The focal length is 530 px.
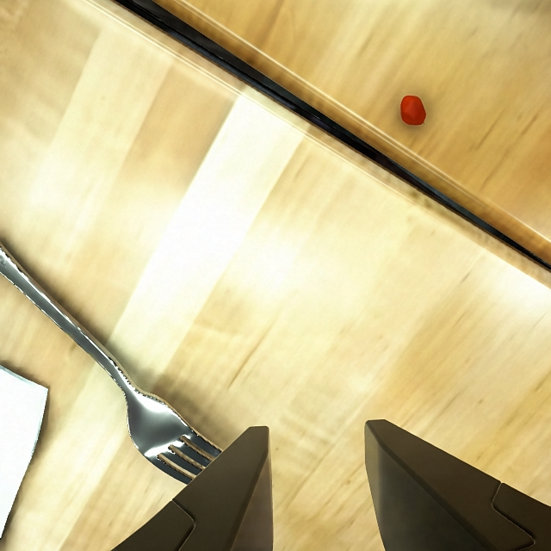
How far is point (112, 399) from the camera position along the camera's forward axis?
0.748 feet

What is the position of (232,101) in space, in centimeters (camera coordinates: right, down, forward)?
(-1.5, -6.2, 18.7)

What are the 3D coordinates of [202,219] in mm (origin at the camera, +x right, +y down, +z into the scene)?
(-28, -21, 201)

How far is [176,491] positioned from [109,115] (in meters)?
0.164

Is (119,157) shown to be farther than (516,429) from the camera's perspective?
No

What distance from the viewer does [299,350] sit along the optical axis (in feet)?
0.703

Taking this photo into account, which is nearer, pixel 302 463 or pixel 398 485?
pixel 398 485

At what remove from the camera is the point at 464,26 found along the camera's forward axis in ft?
0.571

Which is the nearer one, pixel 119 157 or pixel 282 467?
pixel 119 157

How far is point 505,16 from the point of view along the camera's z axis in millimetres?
172

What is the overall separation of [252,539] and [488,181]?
0.157 metres

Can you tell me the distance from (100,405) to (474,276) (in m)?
0.164

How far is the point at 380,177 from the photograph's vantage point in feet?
0.628

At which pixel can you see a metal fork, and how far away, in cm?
(159, 433), 21.0 cm

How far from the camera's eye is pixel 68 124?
7.62 inches

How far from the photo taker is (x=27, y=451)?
0.764ft

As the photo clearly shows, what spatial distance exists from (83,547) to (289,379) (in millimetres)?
137

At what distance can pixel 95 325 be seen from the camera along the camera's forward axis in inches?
8.58
